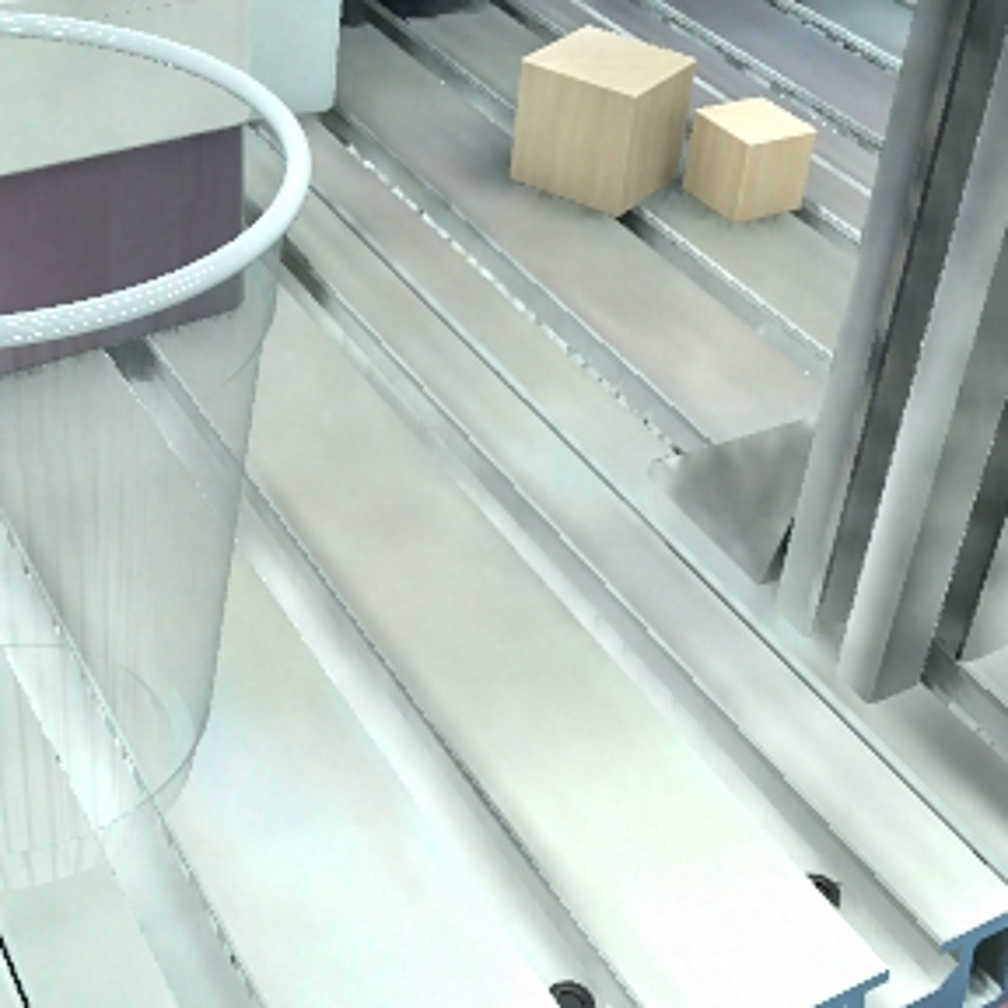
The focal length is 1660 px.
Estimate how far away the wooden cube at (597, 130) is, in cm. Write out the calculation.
Physical size: about 4.1 cm
Edge pixels: (585, 205), (614, 32)
Size in pixels = sqrt((614 - 585)^2 + (205 - 32)^2) = 175 px
Depth = focal length * physical size / size in pixels = 1660 * 4.1 / 175 = 38.9 cm
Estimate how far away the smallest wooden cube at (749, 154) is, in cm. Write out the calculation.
Physical size: about 3.0 cm
Edge pixels: (738, 223), (759, 98)
Size in pixels = sqrt((759 - 738)^2 + (223 - 98)^2) = 127 px
Depth = focal length * physical size / size in pixels = 1660 * 3.0 / 127 = 39.2 cm
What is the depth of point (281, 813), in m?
0.218
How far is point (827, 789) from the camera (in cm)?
23.0
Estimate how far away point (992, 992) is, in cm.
22.7
